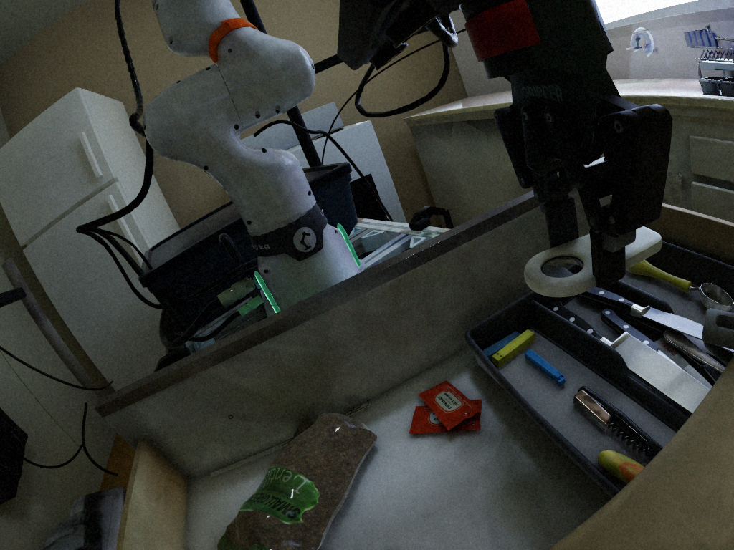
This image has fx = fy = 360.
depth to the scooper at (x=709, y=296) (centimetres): 30.8
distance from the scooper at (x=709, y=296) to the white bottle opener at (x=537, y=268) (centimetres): 34.8
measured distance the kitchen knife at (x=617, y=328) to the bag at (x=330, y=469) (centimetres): 35.6
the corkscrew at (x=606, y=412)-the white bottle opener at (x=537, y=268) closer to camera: white bottle opener
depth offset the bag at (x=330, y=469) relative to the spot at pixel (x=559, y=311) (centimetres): -9.8
